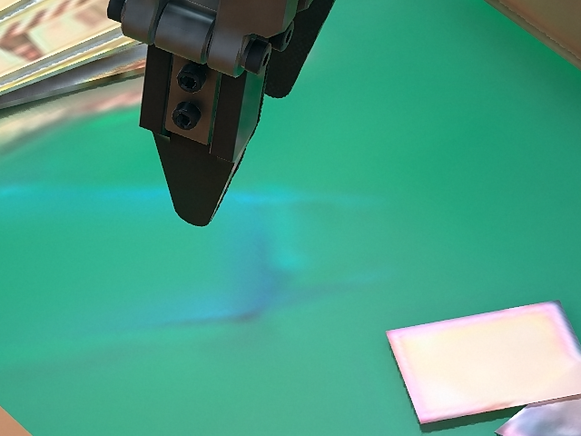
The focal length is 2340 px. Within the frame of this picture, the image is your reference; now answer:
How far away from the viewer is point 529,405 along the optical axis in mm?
675

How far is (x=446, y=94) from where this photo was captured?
2.593 feet

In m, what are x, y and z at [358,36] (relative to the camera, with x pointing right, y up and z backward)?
(0.024, 0.063, -0.817)

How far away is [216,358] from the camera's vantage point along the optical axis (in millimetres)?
696

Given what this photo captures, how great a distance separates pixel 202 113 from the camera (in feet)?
1.471

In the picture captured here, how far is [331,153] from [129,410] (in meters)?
0.131

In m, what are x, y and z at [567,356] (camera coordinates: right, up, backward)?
(0.082, -0.041, -0.688)

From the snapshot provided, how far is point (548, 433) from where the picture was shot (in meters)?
0.666

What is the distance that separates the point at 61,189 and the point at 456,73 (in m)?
0.143

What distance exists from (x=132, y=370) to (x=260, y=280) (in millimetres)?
54

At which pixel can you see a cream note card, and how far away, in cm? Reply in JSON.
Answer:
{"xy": [487, 347], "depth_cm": 69.2}

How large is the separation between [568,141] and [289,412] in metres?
0.153

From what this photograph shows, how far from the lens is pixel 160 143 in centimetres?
46.8

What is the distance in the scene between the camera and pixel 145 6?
1.383 feet

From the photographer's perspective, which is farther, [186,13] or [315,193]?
[315,193]

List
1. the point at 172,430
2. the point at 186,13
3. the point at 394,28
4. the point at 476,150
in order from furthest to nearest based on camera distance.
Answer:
the point at 394,28 → the point at 476,150 → the point at 172,430 → the point at 186,13

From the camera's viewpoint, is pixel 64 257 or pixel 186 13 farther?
pixel 64 257

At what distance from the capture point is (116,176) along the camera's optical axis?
30.02 inches
